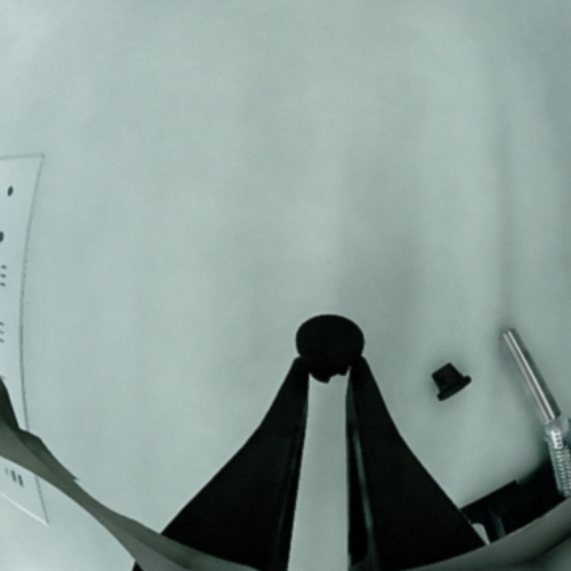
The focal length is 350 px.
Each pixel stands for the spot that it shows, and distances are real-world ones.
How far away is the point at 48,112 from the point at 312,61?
0.677 ft

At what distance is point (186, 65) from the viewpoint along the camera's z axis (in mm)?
188

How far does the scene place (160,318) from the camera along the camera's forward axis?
18.7 centimetres

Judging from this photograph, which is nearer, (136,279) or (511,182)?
(511,182)

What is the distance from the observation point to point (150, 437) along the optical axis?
0.188m

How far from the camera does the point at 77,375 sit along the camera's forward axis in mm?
197

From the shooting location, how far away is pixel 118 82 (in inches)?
7.71

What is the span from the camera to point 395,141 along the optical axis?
16.8 centimetres

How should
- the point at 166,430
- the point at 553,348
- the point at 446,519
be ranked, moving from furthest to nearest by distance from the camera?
1. the point at 166,430
2. the point at 553,348
3. the point at 446,519

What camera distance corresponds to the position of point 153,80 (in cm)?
19.1

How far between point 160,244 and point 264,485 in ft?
0.515

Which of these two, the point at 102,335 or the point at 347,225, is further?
the point at 102,335

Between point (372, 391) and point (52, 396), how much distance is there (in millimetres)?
224

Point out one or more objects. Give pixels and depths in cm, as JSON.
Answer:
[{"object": "black rubber stopper", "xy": [332, 356], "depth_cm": 8.9}]

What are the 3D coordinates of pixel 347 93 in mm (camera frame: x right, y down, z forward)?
(33, -106, 172)

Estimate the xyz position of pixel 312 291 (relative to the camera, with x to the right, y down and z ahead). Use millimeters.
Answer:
(13, 3, 174)

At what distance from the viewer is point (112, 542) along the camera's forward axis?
196 mm

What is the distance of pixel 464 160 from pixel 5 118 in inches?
14.18
